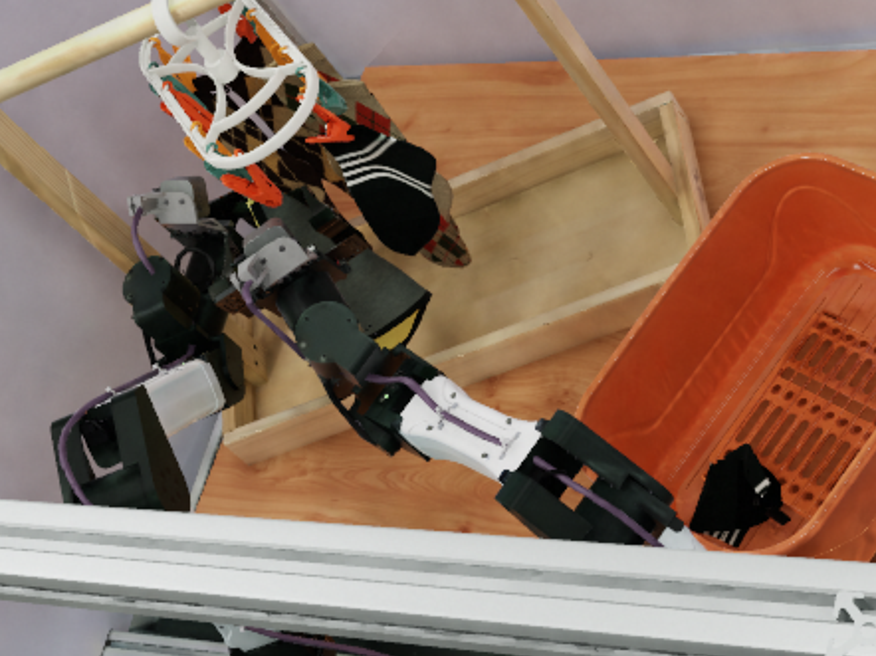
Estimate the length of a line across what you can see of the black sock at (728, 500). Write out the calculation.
Physical size ≈ 9.2 cm
Endpoints: (691, 518), (776, 478)
Size in pixels = √((776 - 691)² + (518 - 478)²) = 94 px
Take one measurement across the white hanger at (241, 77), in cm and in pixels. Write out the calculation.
Physical size ≈ 12.6 cm
Endpoints: (184, 128), (287, 37)
Size in pixels = √((287 - 184)² + (128 - 37)²) = 137 px
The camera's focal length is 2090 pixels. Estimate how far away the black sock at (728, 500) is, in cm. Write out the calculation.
Depth = focal length · physical size / size in pixels = 2090 · 9.2 / 94 = 204.6 cm
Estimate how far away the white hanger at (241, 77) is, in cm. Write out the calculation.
Depth = focal length · physical size / size in pixels = 2090 · 12.6 / 137 = 192.2 cm
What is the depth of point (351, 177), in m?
1.96
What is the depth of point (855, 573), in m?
0.81
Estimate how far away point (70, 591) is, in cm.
103.2
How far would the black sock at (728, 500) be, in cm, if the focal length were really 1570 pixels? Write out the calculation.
Depth = focal length · physical size / size in pixels = 1570 · 9.2 / 94 = 153.7 cm
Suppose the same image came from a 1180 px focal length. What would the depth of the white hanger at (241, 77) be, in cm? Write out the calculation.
Depth = focal length · physical size / size in pixels = 1180 · 12.6 / 137 = 108.5 cm
